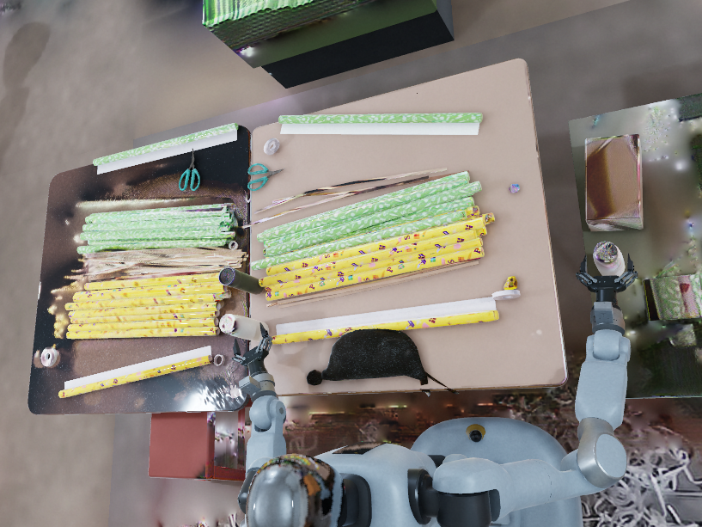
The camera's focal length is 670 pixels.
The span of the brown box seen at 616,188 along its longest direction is 1 foot.
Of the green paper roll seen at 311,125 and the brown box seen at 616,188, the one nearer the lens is the brown box.
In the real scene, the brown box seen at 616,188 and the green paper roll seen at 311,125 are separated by 3 feet, point to point.
